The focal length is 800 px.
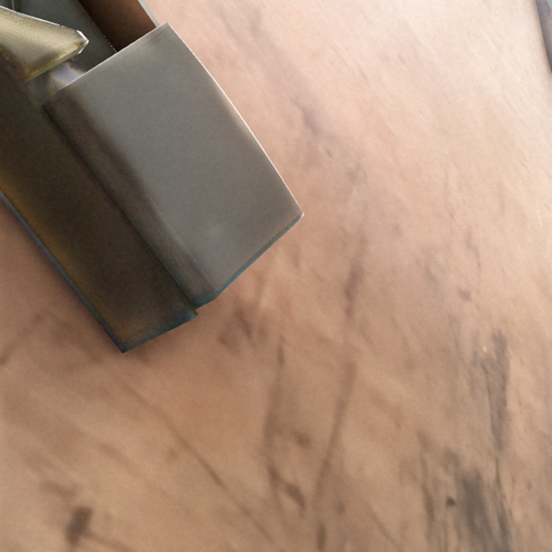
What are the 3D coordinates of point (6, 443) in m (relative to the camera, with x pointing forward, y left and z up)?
(0.185, 0.062, -0.039)

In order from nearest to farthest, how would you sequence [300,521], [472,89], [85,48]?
1. [85,48]
2. [300,521]
3. [472,89]

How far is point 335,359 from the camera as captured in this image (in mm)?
283

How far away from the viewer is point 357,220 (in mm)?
326

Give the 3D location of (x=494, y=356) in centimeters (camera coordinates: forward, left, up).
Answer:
(36.8, -10.0, -3.7)

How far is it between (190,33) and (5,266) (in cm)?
12.8

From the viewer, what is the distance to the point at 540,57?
57.3 cm

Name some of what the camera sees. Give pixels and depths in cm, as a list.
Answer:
- grey open tool box (58, 185): 19.5 cm
- grey rectangular block (187, 139): 20.7 cm

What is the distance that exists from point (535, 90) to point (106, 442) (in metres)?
0.43

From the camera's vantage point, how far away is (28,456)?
0.19 meters

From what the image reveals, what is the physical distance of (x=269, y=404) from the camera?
25.2 cm

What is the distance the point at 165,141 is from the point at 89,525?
3.76 inches

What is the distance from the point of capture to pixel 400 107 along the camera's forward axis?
1.275 feet

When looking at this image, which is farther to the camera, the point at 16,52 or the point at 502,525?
the point at 502,525

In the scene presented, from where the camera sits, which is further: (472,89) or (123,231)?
(472,89)

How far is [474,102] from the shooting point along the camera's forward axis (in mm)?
457

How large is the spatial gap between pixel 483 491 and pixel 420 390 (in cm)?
5.0

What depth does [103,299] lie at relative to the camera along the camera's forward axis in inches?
8.23
